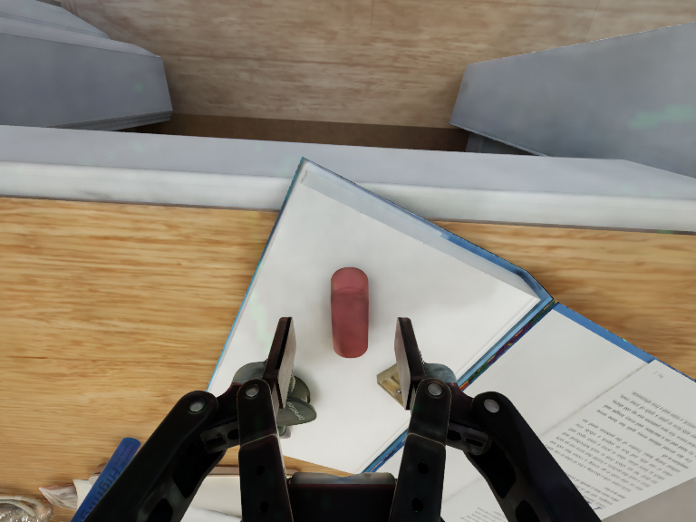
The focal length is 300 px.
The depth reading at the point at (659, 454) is 0.196 m.
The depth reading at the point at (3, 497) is 0.343 m.
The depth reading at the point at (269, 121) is 0.824 m.
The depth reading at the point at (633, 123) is 0.296 m.
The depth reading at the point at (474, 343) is 0.190 m.
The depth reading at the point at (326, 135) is 0.840 m.
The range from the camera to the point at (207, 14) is 0.709 m.
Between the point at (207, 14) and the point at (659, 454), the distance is 1.027 m.
